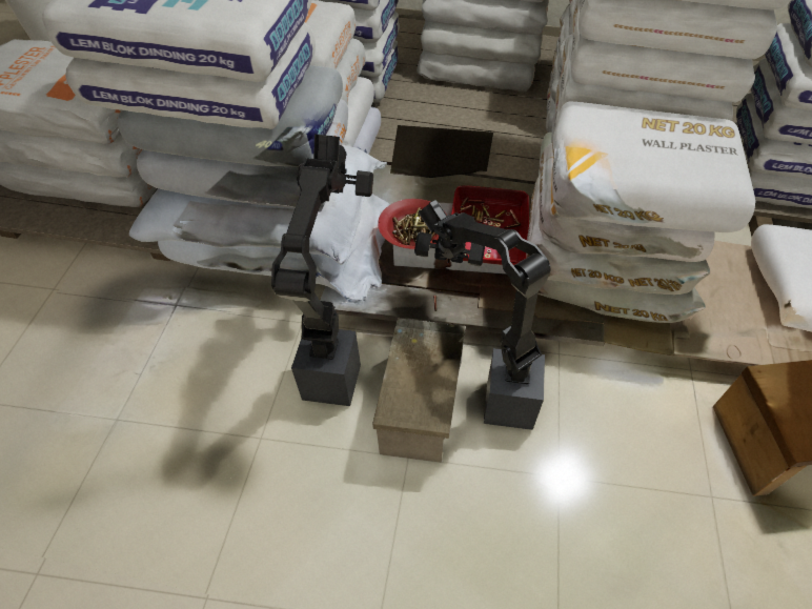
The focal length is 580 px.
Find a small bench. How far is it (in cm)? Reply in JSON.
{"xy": [424, 377], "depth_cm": 148.7}
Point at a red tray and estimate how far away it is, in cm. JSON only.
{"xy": [490, 196], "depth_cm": 189.2}
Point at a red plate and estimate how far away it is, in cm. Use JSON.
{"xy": [387, 220], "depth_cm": 180.1}
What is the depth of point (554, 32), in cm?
284.5
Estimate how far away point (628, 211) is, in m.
1.434
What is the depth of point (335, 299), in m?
1.767
